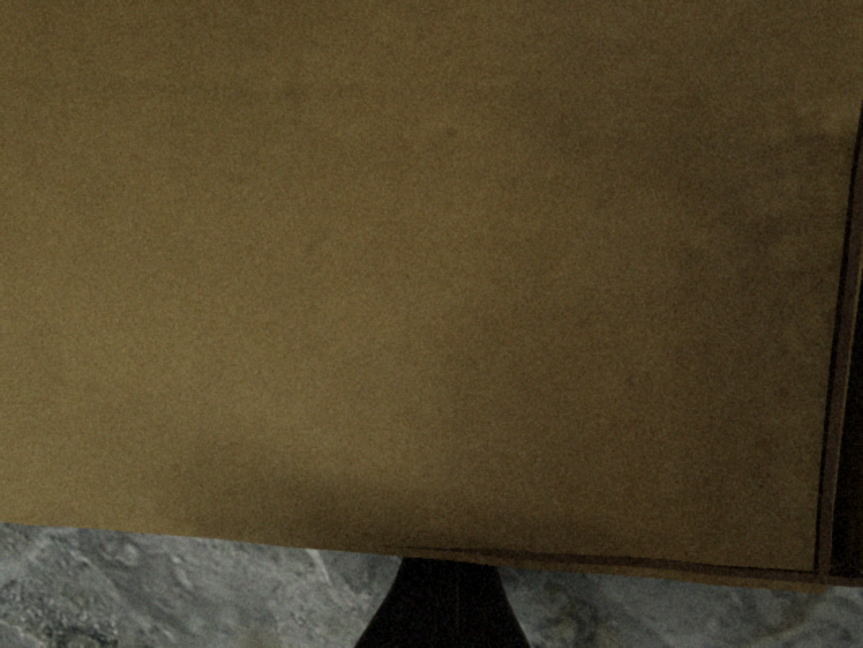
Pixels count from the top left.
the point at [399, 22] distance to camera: 0.059 metres
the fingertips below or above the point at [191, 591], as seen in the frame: above
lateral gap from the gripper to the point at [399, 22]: 0.010 metres to the left
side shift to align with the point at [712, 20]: 0.033 metres to the right
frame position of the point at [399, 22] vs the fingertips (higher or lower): higher
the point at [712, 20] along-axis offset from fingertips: 0.009 metres
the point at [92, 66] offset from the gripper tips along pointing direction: 0.005 metres
